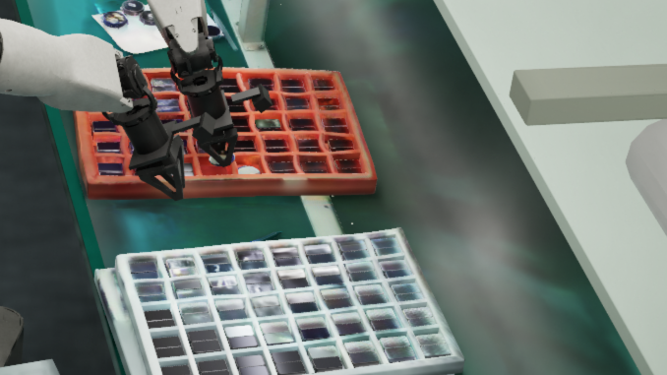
Tell me the distance between the point at (30, 258) and the orange tray seen at (292, 184). (in metres) Answer in JSON.
Answer:
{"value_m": 1.23}
From the camera, how far is the orange tray seen at (292, 184), in metres? Answer in JSON.
Answer:
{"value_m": 3.89}
Depth comparison between the point at (30, 258) and the point at (135, 75): which is farther? Answer in JSON.
Answer:
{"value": "point at (30, 258)"}
Can you estimate how far the point at (112, 37) is from the point at (280, 86), in metres? Answer in JSON.
Answer:
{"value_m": 0.36}
